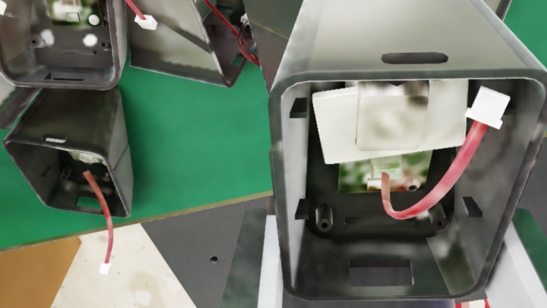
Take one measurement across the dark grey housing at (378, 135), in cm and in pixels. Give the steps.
Real size ≈ 4.1 cm
Endpoints: (270, 137), (544, 133)
Size in the image = √((544 - 270)² + (137 - 133)²) = 274 px
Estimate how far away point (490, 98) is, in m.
0.094
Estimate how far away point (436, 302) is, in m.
0.448
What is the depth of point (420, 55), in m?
0.093
